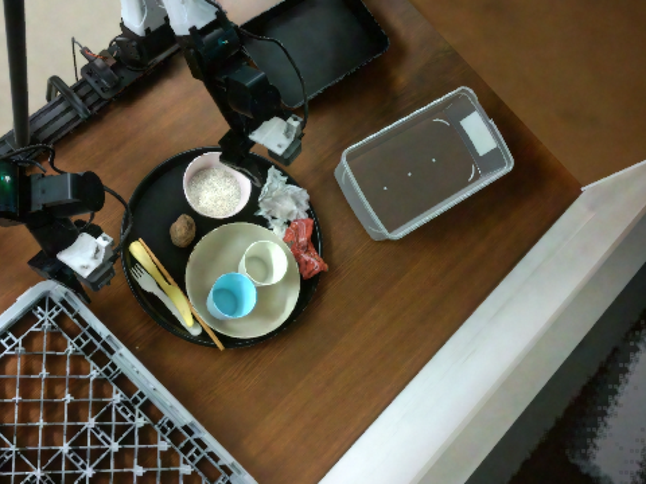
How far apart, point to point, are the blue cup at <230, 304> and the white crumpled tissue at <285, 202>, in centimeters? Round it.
21 cm
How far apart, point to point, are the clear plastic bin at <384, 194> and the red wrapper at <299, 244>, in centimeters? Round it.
21 cm
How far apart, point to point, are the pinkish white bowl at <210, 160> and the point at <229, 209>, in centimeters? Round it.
9 cm
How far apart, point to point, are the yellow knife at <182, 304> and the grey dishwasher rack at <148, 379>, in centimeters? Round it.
17 cm
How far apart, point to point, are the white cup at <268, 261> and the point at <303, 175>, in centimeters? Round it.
19 cm
